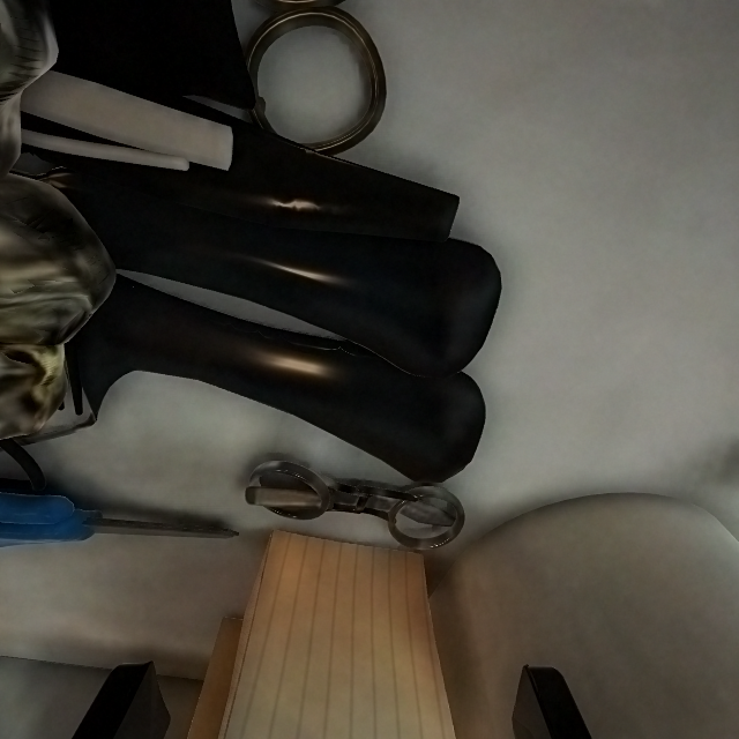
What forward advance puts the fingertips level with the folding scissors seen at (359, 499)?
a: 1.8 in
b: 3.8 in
a
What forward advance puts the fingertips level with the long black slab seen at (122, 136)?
0.6 in.
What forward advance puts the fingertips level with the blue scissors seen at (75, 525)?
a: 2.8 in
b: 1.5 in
b
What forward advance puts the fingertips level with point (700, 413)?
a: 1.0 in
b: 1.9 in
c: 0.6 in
b
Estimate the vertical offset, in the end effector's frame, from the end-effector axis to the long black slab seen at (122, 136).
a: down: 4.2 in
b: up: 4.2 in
b
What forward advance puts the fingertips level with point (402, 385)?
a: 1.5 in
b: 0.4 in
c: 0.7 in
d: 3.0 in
a
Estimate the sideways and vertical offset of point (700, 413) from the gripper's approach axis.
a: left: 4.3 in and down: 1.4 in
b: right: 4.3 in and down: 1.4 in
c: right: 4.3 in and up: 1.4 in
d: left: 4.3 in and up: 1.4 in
c
